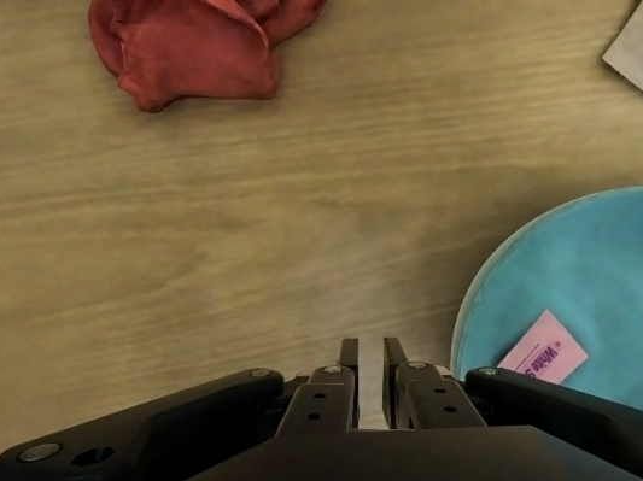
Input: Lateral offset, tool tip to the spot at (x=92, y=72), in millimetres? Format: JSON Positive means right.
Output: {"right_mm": -166}
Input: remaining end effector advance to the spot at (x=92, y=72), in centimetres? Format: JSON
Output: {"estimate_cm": 8.5}
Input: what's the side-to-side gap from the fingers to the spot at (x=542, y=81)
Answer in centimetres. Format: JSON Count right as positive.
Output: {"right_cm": 10.4}
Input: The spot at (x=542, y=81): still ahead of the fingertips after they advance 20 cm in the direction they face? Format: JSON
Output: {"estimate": false}
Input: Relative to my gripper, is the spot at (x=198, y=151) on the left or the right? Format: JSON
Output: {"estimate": "left"}
